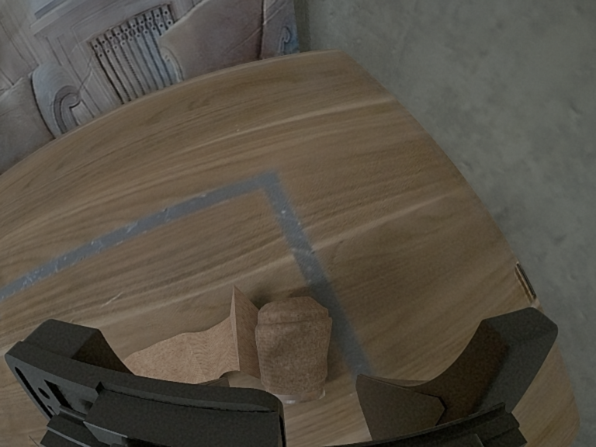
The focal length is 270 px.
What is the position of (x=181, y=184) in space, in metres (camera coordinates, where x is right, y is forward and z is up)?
(-0.128, 0.282, 0.043)

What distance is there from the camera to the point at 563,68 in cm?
13.0

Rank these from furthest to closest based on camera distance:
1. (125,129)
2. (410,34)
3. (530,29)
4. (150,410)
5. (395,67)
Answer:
(395,67), (125,129), (410,34), (530,29), (150,410)

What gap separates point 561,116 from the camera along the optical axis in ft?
0.502

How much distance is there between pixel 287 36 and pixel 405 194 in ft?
1.122

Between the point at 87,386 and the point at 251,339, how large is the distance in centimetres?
16.9

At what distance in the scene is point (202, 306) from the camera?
0.732 feet

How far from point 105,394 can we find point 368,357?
21.6 centimetres

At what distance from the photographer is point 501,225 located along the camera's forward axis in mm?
274

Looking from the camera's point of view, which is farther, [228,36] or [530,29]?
[228,36]

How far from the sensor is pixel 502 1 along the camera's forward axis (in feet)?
0.486

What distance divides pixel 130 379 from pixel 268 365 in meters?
0.151

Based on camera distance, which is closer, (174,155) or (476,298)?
(476,298)

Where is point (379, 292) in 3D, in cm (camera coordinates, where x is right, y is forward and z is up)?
(7.3, 23.4, -6.2)

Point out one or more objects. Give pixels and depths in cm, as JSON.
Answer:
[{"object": "tan wrap", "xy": [286, 356], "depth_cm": 16.2}]

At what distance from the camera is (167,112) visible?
0.340 metres

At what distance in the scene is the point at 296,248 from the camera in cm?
25.1

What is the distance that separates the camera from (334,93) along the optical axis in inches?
14.26
